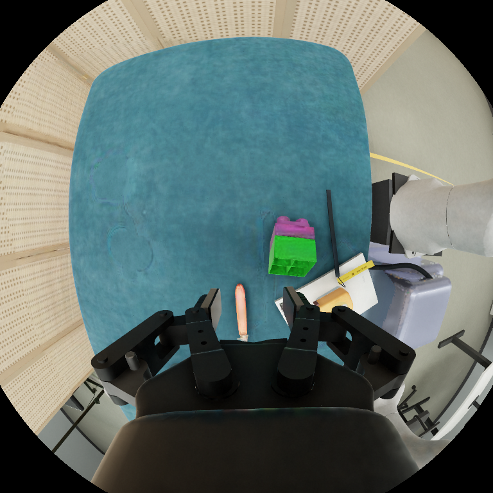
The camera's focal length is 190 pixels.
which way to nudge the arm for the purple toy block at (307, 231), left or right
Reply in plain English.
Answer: The answer is right.
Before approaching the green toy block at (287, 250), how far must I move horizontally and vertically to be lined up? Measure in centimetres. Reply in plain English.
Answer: Jog 5.0 cm right and 1.9 cm up.
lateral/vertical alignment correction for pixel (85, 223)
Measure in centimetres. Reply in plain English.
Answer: Roughly 38.9 cm left and 6.6 cm up.
